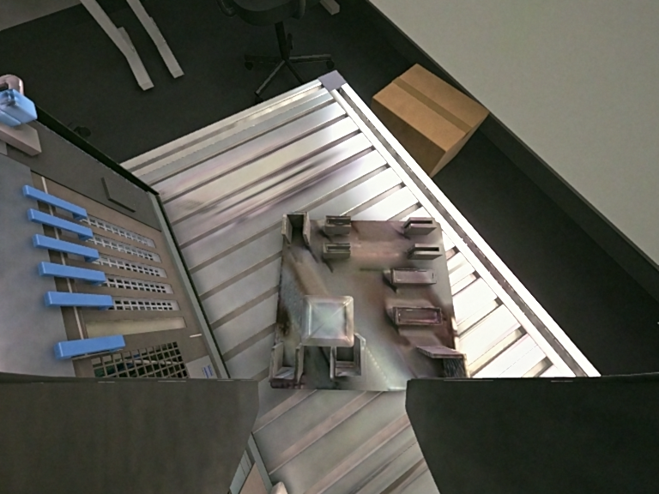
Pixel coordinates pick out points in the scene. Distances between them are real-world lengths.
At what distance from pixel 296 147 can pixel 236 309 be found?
0.856 ft

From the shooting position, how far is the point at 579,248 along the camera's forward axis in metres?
1.106

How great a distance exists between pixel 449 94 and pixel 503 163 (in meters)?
0.574

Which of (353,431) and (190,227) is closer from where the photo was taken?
(353,431)

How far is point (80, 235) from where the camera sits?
161 mm

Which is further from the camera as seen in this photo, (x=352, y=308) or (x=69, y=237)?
(x=69, y=237)

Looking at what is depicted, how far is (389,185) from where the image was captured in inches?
12.44

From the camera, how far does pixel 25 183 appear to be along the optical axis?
141mm

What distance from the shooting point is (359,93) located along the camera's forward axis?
4.753 feet

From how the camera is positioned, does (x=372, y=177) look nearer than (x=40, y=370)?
No

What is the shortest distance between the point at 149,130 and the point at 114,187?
166.9 centimetres

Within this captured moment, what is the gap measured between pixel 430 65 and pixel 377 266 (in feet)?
5.899

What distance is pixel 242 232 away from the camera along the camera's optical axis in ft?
0.963

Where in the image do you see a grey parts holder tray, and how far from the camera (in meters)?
(371, 292), 0.264 meters

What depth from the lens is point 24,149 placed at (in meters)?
0.152

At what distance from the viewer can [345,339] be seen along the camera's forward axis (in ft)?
0.380

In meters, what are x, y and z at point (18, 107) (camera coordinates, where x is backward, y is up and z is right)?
(-0.141, 0.094, -0.211)

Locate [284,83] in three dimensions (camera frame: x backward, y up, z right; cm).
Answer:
(-148.7, 116.9, -32.2)
